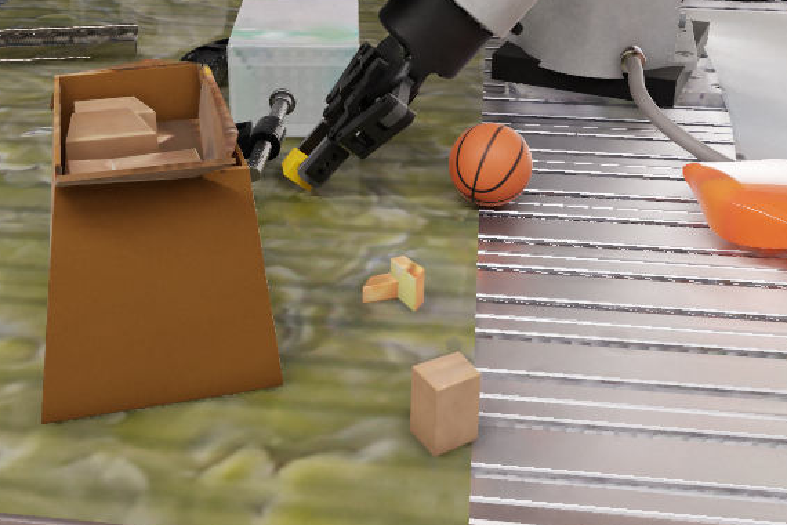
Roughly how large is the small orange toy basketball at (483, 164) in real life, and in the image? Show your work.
Real span ≈ 6.1 cm
Edges: (448, 164), (532, 164)
Apparent span = 532 - 448 = 84 px
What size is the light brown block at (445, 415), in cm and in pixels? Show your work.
Real span ≈ 4.8 cm
Edges: (444, 453), (447, 355)
Apparent span = √((447 - 444)² + (453 - 355)²) = 98 px
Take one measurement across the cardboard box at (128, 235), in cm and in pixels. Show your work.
Real span ≈ 10.2 cm
Edges: (49, 249), (256, 215)
Apparent span = √((256 - 49)² + (249 - 215)²) = 210 px
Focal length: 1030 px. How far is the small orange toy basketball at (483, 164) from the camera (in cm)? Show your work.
Depth = focal length × real span / apparent span = 1030 × 6.1 / 84 = 74.8 cm
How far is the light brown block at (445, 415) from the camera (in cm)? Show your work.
Depth = focal length × real span / apparent span = 1030 × 4.8 / 98 = 50.4 cm
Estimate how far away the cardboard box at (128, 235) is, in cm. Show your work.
Depth = focal length × real span / apparent span = 1030 × 10.2 / 210 = 50.0 cm
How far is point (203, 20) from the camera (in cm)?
122.2
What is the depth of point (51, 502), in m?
0.482
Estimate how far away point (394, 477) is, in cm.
49.9
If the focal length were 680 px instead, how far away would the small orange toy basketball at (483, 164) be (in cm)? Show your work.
Depth = focal length × real span / apparent span = 680 × 6.1 / 84 = 49.4 cm
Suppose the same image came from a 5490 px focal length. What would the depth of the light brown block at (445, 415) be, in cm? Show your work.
Depth = focal length × real span / apparent span = 5490 × 4.8 / 98 = 268.9 cm
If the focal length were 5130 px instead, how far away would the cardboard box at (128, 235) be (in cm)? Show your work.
Depth = focal length × real span / apparent span = 5130 × 10.2 / 210 = 249.2 cm
